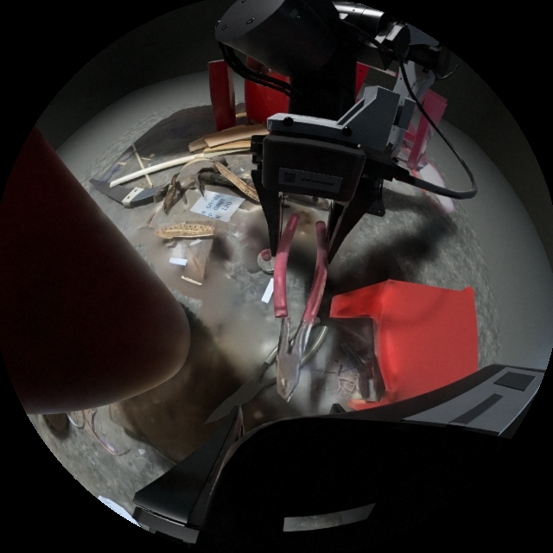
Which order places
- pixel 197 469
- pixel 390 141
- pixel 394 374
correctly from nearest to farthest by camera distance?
pixel 197 469 → pixel 394 374 → pixel 390 141

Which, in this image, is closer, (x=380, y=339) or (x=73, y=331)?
(x=73, y=331)

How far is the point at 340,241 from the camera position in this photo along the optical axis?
0.159 meters

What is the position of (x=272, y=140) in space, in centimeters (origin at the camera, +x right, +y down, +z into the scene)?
(-0.1, -5.0, 6.1)

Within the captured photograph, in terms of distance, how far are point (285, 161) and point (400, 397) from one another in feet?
0.801

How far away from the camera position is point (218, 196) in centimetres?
40.1

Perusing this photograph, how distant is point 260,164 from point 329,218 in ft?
0.274

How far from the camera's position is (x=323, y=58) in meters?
0.068

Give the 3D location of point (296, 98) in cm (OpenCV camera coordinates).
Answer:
(1.5, -13.5, 10.5)

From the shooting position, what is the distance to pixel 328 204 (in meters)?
0.383

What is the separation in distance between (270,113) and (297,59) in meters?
0.595

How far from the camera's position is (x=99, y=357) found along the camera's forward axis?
8.2 cm

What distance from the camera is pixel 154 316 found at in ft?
0.509

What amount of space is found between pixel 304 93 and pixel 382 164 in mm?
95

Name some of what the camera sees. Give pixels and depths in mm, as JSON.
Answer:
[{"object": "long pale slat", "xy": [193, 157], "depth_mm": 450}, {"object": "wooden stave", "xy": [241, 134], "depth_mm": 493}, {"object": "red handled pliers", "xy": [289, 356], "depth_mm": 141}, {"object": "beige handled shears", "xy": [239, 399], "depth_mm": 240}]

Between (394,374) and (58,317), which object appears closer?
(58,317)

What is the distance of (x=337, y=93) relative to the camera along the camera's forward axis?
0.096 meters

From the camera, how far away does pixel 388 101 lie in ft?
0.151
